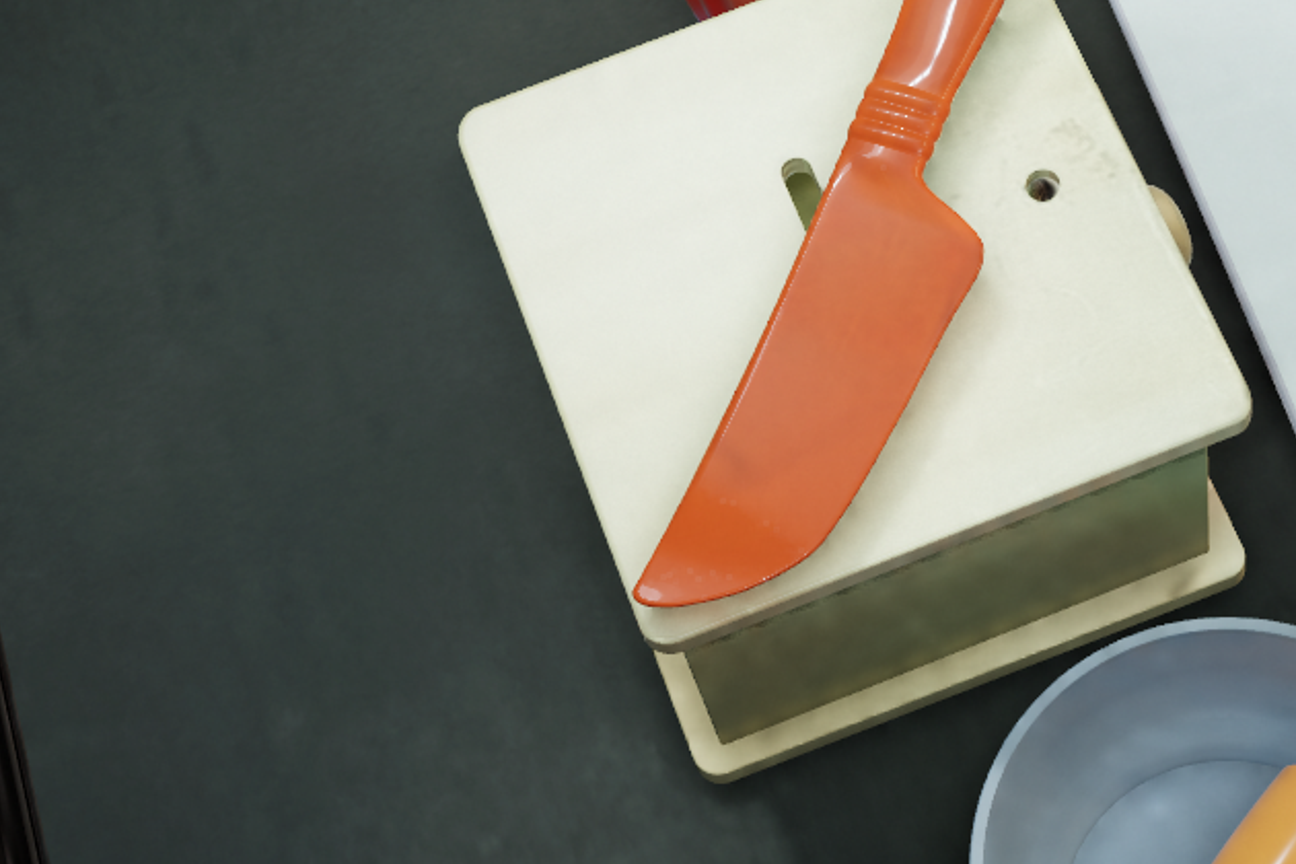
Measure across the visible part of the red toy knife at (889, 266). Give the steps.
True size ≈ 4.1 cm
Opposite edges: (808, 230), (964, 300)
Size in pixels = √((964 − 808)² + (300 − 230)²) = 171 px
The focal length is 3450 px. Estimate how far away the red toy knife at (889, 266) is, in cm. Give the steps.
Depth = focal length × true size / size in pixels = 3450 × 4.1 / 171 = 82.7 cm
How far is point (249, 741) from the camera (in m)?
0.904
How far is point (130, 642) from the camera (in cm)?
92.4
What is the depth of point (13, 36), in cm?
102.7
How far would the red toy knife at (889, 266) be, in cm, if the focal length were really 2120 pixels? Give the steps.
Depth = focal length × true size / size in pixels = 2120 × 4.1 / 171 = 50.8 cm
